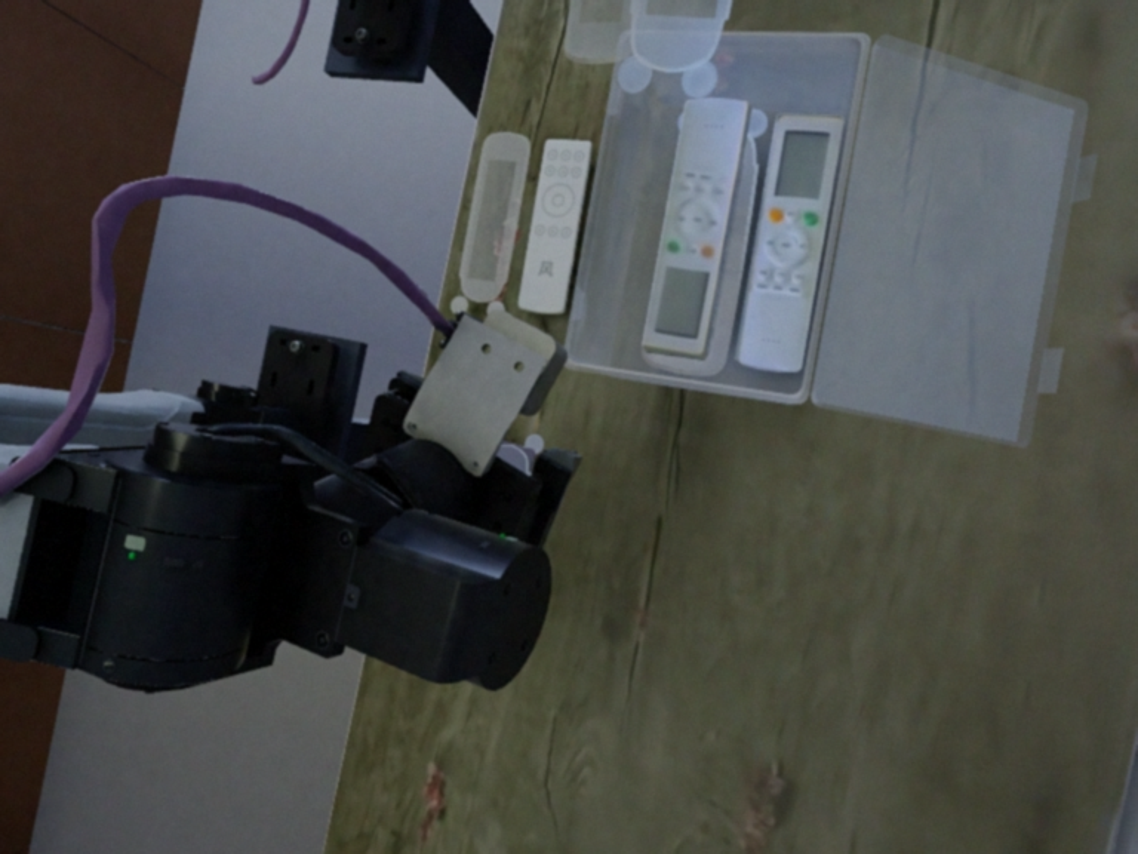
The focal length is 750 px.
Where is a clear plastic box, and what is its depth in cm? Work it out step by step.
Pixel: (978, 242)
Edge pixels: (927, 428), (990, 68)
Size in the image = sqrt((990 - 927)^2 + (428 - 68)^2) = 365 px
True size: about 25.2 cm
Distance from the camera = focal length * true size / size in the image = 750 * 25.2 / 365 = 51.8 cm
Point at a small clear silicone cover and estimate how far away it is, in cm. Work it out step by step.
Pixel: (482, 240)
Edge pixels: (480, 302), (507, 132)
Size in the image = sqrt((507 - 480)^2 + (302 - 132)^2) = 172 px
True size: about 15.4 cm
Distance from the camera = focal length * true size / size in the image = 750 * 15.4 / 172 = 67.2 cm
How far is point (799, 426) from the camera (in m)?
0.587
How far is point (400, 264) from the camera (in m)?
1.544
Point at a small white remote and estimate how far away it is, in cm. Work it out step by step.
Pixel: (554, 209)
Edge pixels: (540, 312), (569, 140)
Size in the image = sqrt((569 - 540)^2 + (312 - 140)^2) = 174 px
True size: about 14.9 cm
Distance from the camera = focal length * true size / size in the image = 750 * 14.9 / 174 = 64.2 cm
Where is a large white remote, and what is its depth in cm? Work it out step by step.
Pixel: (809, 172)
Edge pixels: (766, 370), (810, 114)
Size in the image = sqrt((810 - 766)^2 + (370 - 114)^2) = 260 px
True size: about 20.0 cm
Distance from the camera = focal length * true size / size in the image = 750 * 20.0 / 260 = 57.7 cm
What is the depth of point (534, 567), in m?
0.294
